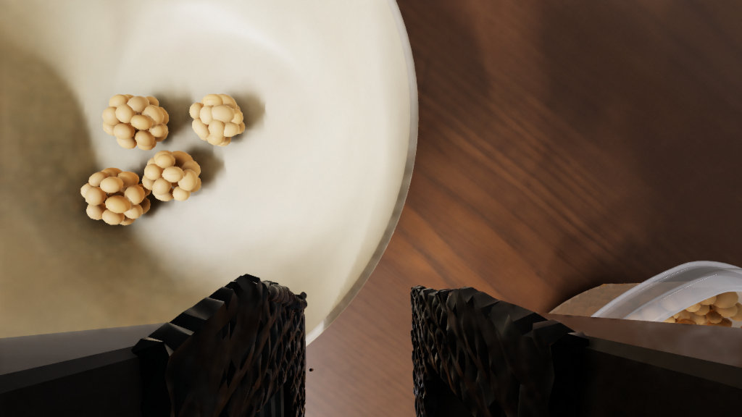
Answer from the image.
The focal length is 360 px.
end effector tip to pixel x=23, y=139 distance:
16.3 cm
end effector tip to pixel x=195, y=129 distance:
11.0 cm
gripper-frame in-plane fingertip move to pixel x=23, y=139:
left by 13.9 cm, then up by 5.0 cm
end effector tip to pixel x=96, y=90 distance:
16.2 cm
